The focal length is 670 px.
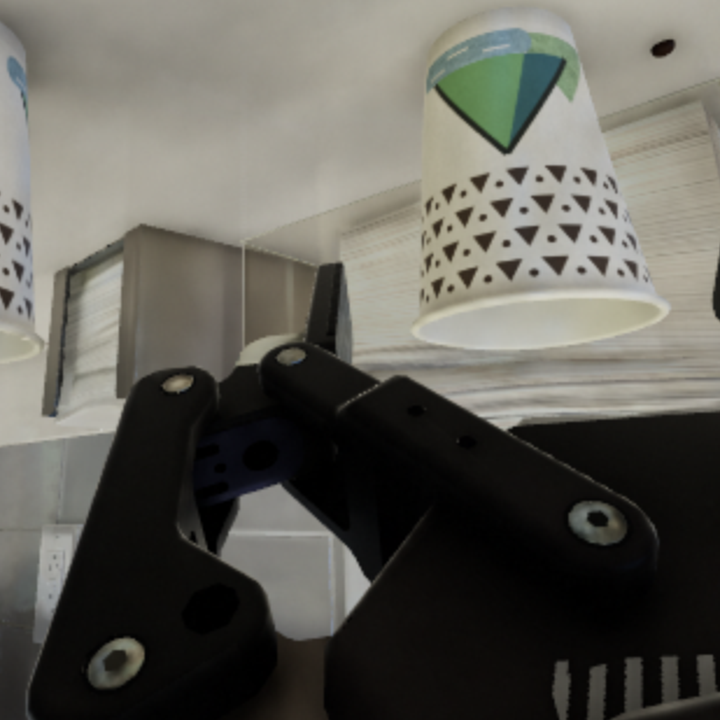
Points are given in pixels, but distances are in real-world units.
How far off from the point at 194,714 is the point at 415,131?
0.956 feet

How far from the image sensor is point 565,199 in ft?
0.680

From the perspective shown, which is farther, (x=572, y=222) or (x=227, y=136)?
(x=227, y=136)

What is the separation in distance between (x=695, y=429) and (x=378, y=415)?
0.043m

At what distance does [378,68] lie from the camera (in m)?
0.263

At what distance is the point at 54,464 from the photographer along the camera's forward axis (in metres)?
0.808

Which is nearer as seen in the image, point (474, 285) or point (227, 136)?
point (474, 285)

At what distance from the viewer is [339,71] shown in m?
0.263

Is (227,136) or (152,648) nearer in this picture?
(152,648)

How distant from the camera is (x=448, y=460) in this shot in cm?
8.3

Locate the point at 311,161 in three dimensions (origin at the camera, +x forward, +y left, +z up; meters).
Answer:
(0.345, 0.026, 0.108)

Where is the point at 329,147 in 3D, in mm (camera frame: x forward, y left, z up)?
(330, 15, 110)

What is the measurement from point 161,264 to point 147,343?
0.175ft

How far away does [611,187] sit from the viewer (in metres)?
0.219

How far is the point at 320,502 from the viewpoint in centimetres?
11.7

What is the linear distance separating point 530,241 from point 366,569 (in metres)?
0.128

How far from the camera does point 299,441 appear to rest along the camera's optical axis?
0.115m
